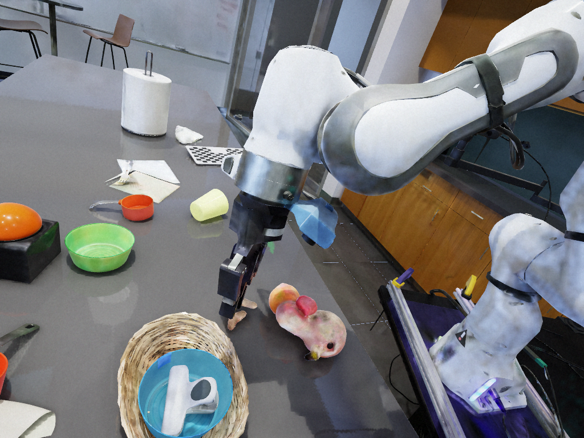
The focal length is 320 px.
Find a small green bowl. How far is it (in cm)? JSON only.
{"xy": [105, 248], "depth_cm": 67.7}
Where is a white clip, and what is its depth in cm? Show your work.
Pixel: (203, 390)
Edge pixels: (166, 398), (217, 406)
Apparent size = sqrt((217 - 166)^2 + (406 - 398)^2) = 52 px
True size ≈ 7.1 cm
Depth = focal length * true size / apparent size = 320 * 7.1 / 52 = 43.7 cm
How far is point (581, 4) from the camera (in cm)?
32.6
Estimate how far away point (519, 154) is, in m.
0.38
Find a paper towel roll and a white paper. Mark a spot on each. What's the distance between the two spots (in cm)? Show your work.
Paper towel roll: at (137, 108), depth ≈ 119.7 cm
White paper: at (168, 175), depth ≈ 103.0 cm
Gap across the image ≈ 33.4 cm
Depth gap = 119.7 - 103.0 = 16.7 cm
Distance = sqrt(gap across the image^2 + depth gap^2) = sqrt(33.4^2 + 16.7^2) = 37.3 cm
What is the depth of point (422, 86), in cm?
27.9
